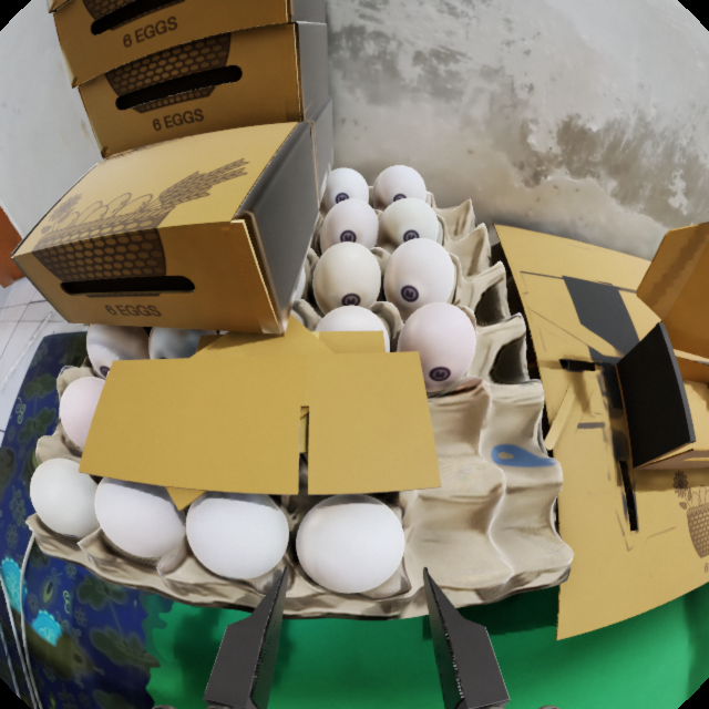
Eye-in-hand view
(1) In the wrist camera image, what side-to-side and up-down translation aligns the tool tip with the slotted cardboard divider at (365, 414)? (in inches)
Solution: 0.1 inches to the right and 2.1 inches up
(2) What do the fingertips have to move, sideways, up/down and forward/back, to reach the spot at (293, 202)? (in inches)
Solution: 1.1 inches to the left, 5.4 inches up and 2.3 inches forward
(3) from the fingertips, is the spot at (681, 311) under 20 inches away
Yes or no?
Solution: yes
(4) How far off is the spot at (157, 288) from the fingertips in each gripper direction? (in inches)
Solution: 3.4 inches to the left, 4.0 inches up and 1.8 inches forward
(5) Along the direction of approach, how far does the slotted cardboard divider at (365, 414) lie ahead of the tips? (in inches)
Solution: approx. 1.1 inches
